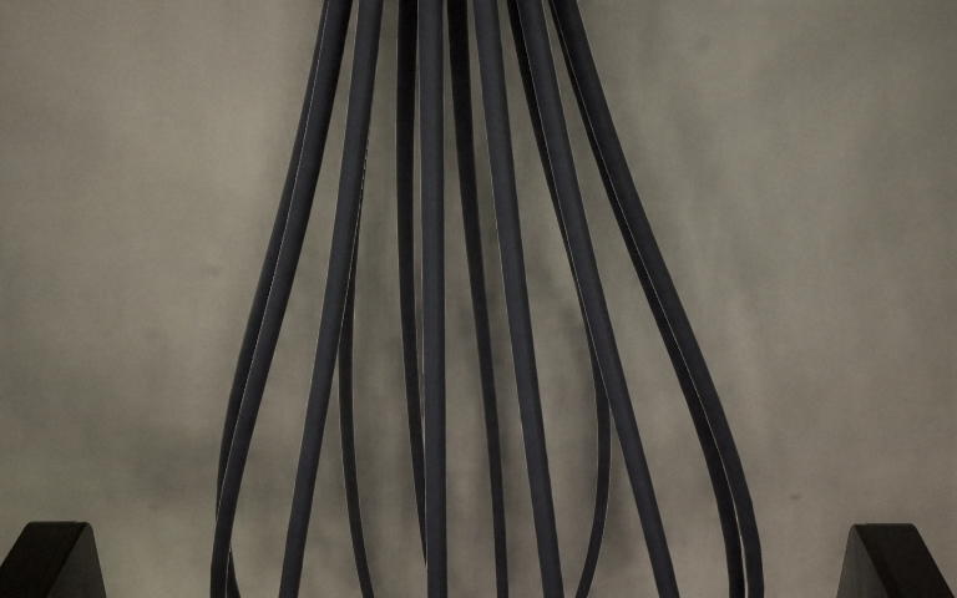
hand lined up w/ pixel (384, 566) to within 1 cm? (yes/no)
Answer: No.
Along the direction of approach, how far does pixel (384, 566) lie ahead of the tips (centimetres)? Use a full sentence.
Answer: Ignoring sideways offset, pixel (384, 566) is ahead of the fingertips along the gripper's pointing direction by 1.5 cm.
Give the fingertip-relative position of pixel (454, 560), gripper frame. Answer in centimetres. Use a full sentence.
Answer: The hand-frame displacement from the fingertips to pixel (454, 560) is 0.2 cm to the left, 1.8 cm down and 1.5 cm forward.
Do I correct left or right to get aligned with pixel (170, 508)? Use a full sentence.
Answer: Relative to the gripper, pixel (170, 508) is on the left.
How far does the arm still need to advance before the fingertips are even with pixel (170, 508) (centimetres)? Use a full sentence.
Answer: Measured along the approach axis, the fingertips are short of pixel (170, 508) by 1.1 cm.
